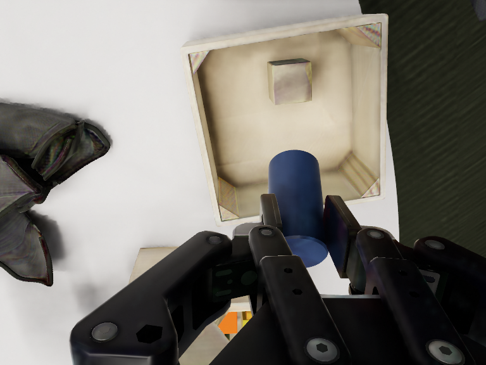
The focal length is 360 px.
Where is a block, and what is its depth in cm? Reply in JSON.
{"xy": [283, 82], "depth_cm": 26.4}
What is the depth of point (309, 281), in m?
0.09
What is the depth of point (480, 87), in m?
1.07
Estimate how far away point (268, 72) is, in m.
0.28
